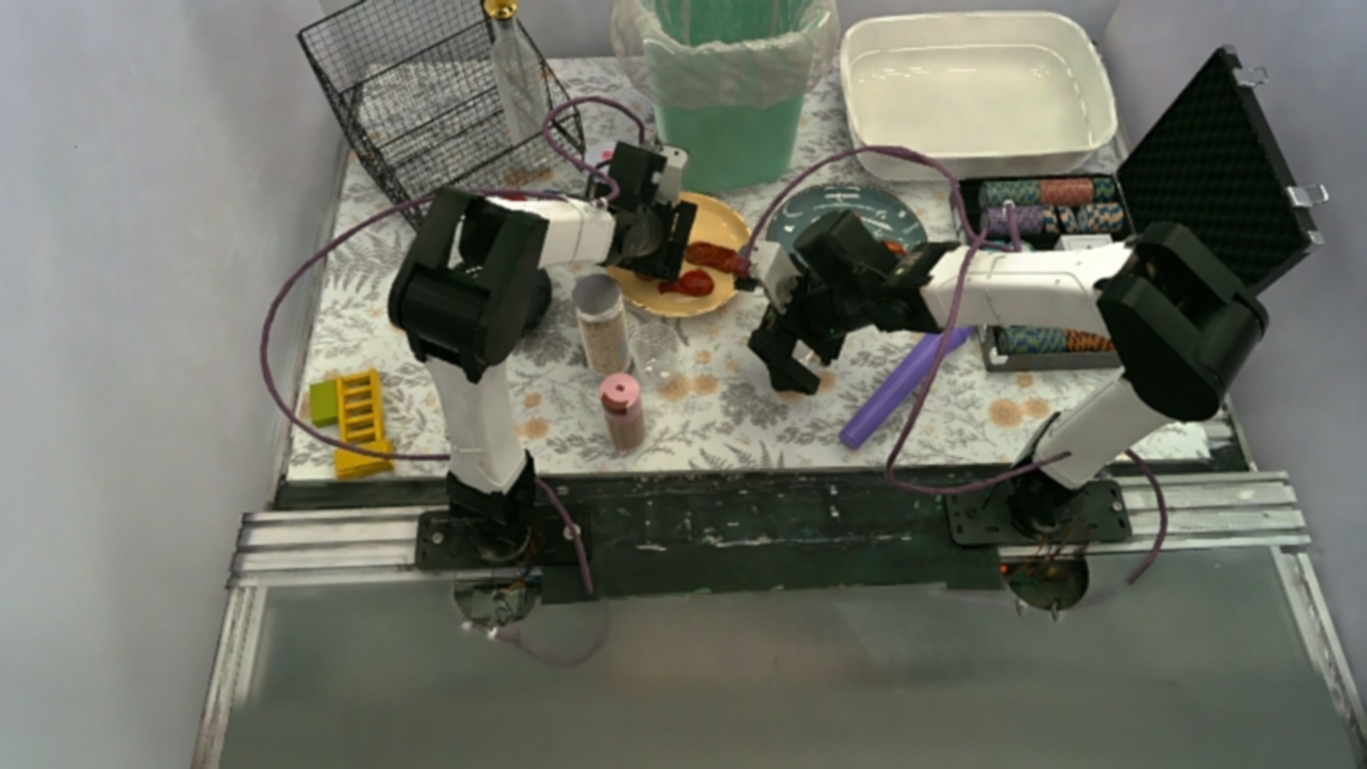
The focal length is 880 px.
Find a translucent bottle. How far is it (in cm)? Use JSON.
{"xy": [522, 98], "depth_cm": 111.7}
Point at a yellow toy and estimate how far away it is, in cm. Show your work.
Pixel: (321, 410)
Endpoints: (313, 424), (382, 410)
Apparent span = √((382 - 313)² + (424 - 410)²) = 70 px
Real span ≈ 8.6 cm
Distance from the camera = focal length · real span / apparent span = 880 · 8.6 / 70 = 108.1 cm
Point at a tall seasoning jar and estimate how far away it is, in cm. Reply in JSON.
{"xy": [606, 346], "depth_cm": 104.5}
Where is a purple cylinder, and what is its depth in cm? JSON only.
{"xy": [897, 396], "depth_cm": 105.9}
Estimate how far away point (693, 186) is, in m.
1.233
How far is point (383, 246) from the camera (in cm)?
122.2
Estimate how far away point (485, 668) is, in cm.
95.3
